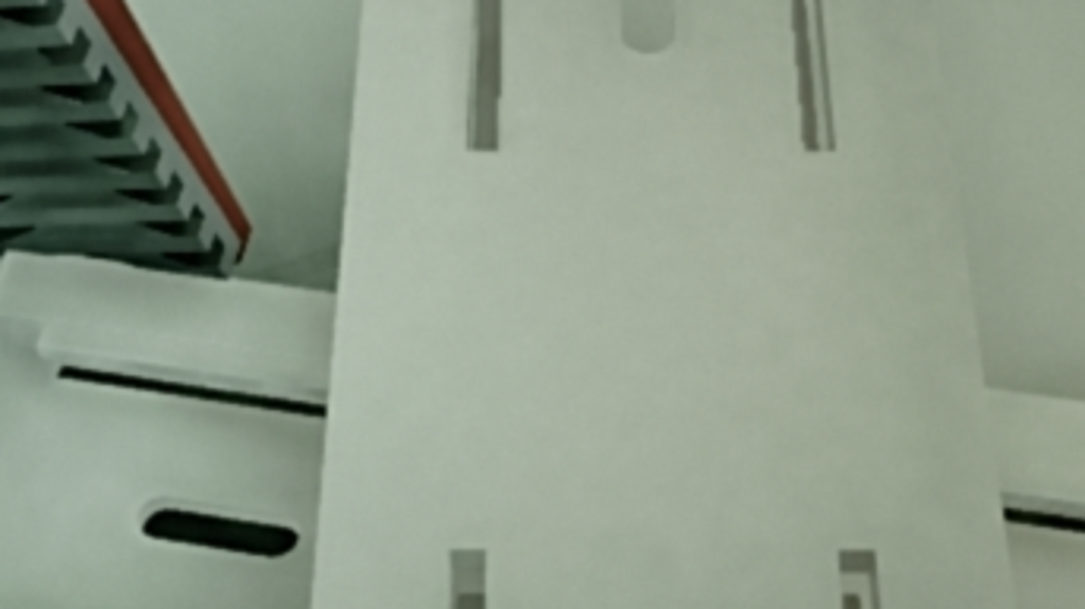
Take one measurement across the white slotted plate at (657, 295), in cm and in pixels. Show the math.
True span ≈ 4.1 cm
Opposite edges: (318, 528), (1005, 528)
Apparent span = 1005 - 318 = 687 px
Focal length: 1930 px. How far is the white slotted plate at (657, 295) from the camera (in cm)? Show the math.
Distance from the camera = focal length × true span / apparent span = 1930 × 4.1 / 687 = 11.5 cm
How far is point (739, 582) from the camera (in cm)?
11.2
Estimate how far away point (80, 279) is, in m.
0.158
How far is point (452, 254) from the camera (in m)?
0.126
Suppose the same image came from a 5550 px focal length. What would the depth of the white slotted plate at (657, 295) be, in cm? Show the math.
Distance from the camera = focal length × true span / apparent span = 5550 × 4.1 / 687 = 33.1 cm
